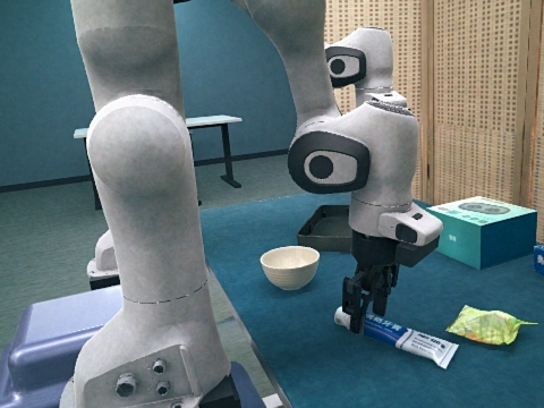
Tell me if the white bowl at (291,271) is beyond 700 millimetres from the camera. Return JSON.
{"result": true}
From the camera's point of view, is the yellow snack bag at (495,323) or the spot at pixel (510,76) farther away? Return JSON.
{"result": "spot at pixel (510,76)"}
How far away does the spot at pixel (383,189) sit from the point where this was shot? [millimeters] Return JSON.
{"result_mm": 624}
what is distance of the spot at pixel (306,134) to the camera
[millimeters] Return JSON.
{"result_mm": 620}
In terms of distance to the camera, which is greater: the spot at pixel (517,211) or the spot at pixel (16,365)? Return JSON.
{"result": "spot at pixel (517,211)"}
